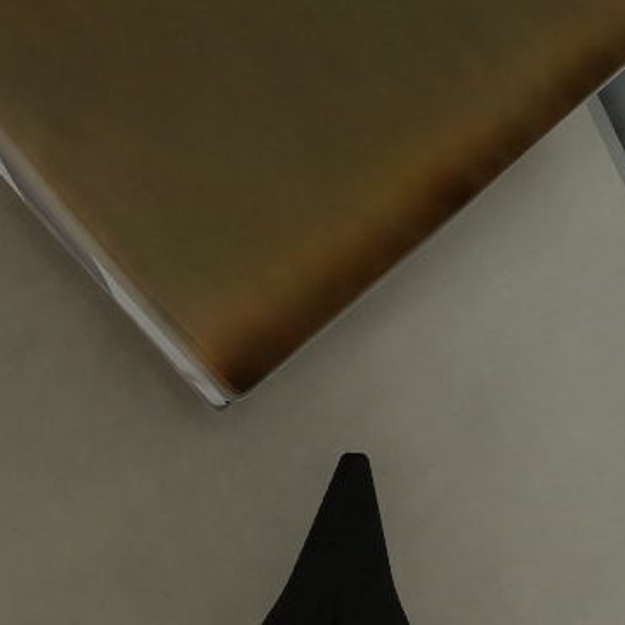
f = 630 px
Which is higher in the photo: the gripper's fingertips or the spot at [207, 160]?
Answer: the spot at [207, 160]
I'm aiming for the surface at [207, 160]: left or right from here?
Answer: left
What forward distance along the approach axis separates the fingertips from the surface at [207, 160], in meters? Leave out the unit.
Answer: 0.017
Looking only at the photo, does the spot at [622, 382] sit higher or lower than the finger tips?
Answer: higher
